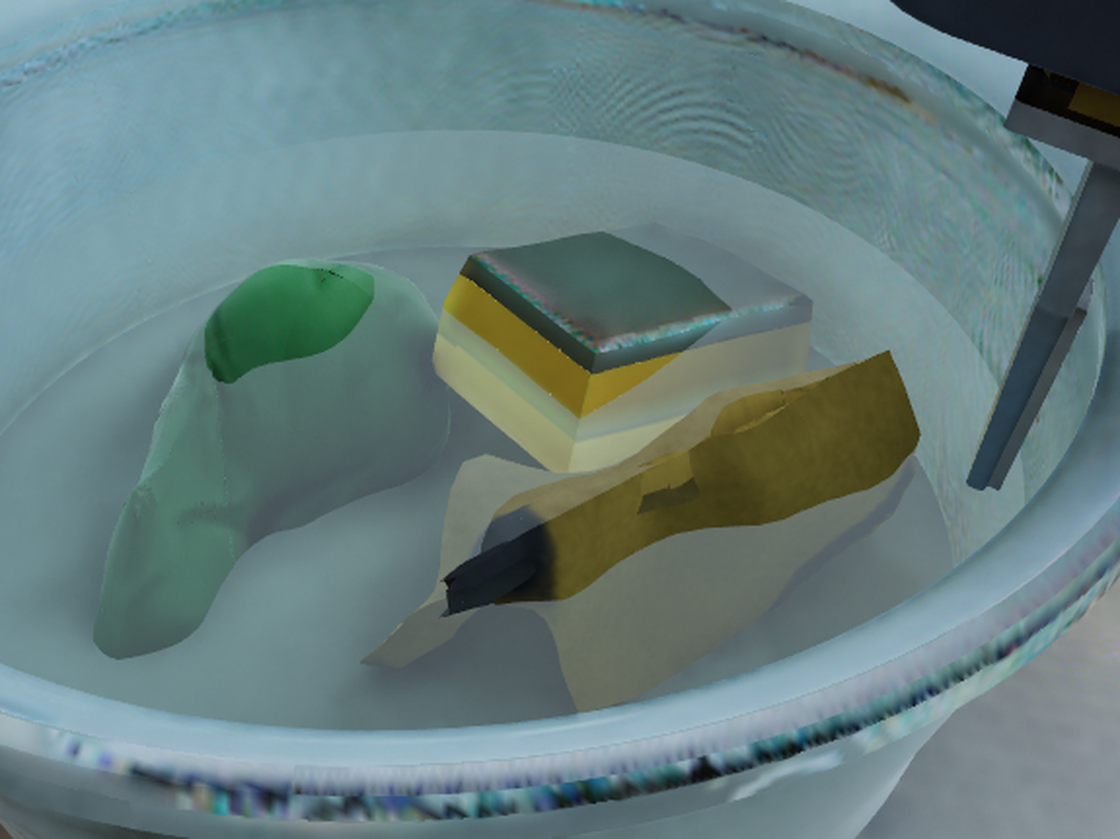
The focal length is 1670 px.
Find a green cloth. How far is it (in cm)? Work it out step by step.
Pixel: (246, 331)
Opposite edges: (204, 339), (373, 282)
Apparent span = sqrt((373 - 204)**2 + (339 - 282)**2) = 178 px
Real span ~ 5.3 cm
Distance = focal length * real span / apparent span = 1670 * 5.3 / 178 = 49.7 cm
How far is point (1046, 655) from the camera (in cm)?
49.4
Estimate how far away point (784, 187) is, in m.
0.523
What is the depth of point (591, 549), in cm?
38.7
